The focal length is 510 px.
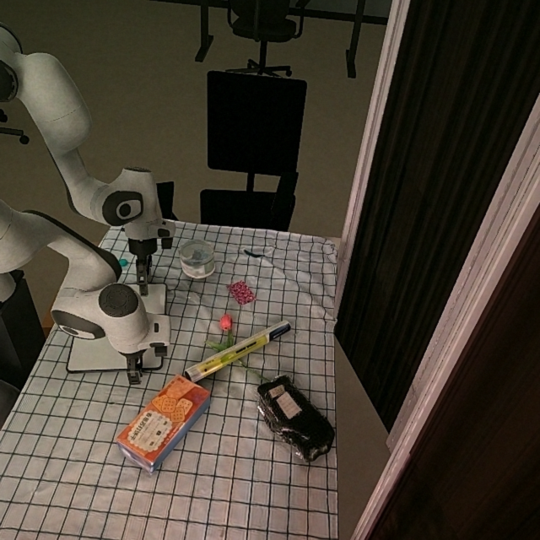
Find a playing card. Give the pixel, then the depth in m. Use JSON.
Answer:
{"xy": [247, 295], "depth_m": 1.442}

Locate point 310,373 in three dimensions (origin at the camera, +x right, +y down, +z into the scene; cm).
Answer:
(10.1, 25.6, 126.2)

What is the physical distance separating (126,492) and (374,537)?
486mm

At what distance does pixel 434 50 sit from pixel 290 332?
0.828 metres

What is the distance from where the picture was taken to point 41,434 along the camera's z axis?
1.088 metres

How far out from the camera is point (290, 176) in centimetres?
210.4

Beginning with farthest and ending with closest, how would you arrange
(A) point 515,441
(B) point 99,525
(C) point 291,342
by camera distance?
(C) point 291,342 → (B) point 99,525 → (A) point 515,441

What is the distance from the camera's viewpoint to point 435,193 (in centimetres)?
142.3

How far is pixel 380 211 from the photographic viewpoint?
1719 mm

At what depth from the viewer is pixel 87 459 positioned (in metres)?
1.056

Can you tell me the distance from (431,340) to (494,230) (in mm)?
455

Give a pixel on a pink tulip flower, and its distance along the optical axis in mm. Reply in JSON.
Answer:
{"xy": [227, 322], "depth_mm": 1326}

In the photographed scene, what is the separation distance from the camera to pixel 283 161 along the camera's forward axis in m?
2.229

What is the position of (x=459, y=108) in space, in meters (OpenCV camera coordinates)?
(0.475, -0.405, 1.276)

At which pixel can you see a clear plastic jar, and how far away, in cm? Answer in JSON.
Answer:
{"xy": [204, 270], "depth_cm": 146.7}

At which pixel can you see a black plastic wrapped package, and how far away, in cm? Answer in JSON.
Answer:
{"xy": [286, 423], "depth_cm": 112.3}

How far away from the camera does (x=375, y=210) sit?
1750mm

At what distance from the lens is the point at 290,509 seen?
1.013 meters

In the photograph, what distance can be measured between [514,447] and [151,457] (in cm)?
70.0

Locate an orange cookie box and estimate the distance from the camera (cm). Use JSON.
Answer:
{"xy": [152, 440], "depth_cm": 104.1}

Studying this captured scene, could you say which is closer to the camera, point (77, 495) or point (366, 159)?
point (77, 495)

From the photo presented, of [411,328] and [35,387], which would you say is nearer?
[35,387]
